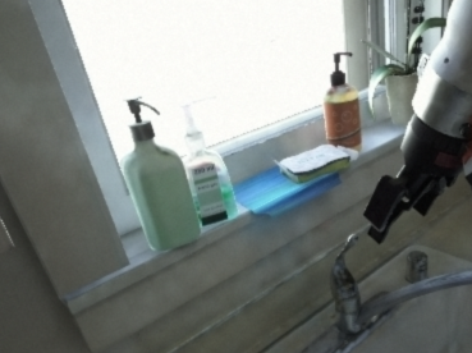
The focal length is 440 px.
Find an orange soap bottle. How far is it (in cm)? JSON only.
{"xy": [344, 119], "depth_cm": 78.1}
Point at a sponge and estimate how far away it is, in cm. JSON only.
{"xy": [296, 166], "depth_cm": 74.0}
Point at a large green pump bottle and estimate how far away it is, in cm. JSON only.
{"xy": [160, 184], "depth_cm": 54.7}
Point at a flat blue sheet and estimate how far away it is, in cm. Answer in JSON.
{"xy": [267, 191], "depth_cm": 71.9}
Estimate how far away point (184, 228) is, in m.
0.58
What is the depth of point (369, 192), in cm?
88.3
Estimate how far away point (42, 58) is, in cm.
44.6
